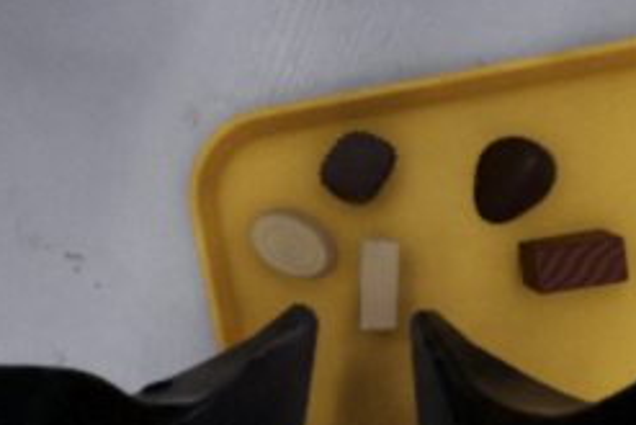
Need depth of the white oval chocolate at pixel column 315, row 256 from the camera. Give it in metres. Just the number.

0.177

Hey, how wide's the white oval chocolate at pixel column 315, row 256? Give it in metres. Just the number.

0.026

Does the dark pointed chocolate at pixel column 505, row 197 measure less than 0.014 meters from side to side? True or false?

false

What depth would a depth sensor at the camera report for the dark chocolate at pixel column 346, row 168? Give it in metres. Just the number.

0.172

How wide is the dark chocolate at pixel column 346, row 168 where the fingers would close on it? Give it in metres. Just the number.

0.025

